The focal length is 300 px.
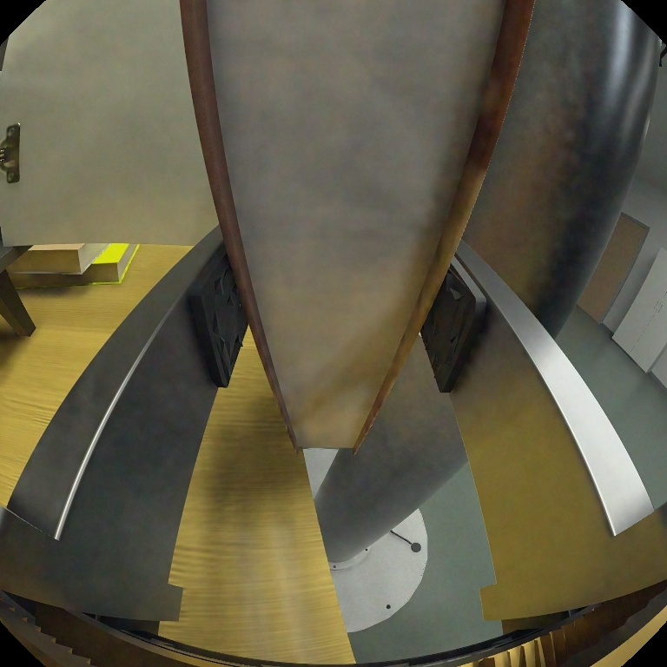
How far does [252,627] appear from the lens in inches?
5.25

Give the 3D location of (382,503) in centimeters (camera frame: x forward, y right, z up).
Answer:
(34.2, 6.2, -21.6)

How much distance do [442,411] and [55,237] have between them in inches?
16.50

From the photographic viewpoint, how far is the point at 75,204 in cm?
20.1

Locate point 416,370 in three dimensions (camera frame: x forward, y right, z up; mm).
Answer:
(252, 71, -32)

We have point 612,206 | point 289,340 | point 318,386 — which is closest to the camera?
point 289,340

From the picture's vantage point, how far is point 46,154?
0.518 feet

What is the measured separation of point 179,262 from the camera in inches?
1.88

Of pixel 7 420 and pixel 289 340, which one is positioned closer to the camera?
pixel 289 340

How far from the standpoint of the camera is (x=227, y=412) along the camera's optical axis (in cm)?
28.5

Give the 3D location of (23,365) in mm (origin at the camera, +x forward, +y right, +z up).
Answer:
(229, -377, -38)

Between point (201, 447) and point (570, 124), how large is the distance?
38.2 cm

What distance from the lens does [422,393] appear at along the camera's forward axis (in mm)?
251

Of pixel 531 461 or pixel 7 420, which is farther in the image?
pixel 7 420

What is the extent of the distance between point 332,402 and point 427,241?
84 millimetres

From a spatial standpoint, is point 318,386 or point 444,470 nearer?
point 318,386

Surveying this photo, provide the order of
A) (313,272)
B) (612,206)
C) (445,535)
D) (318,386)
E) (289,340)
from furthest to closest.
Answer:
1. (445,535)
2. (612,206)
3. (318,386)
4. (289,340)
5. (313,272)

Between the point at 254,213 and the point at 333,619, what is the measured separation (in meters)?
0.250

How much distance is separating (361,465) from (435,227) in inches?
13.40

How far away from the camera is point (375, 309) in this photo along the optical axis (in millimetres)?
70

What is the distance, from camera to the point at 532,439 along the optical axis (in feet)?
0.096

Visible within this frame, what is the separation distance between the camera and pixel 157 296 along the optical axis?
3.9 cm

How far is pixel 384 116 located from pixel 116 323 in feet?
1.402
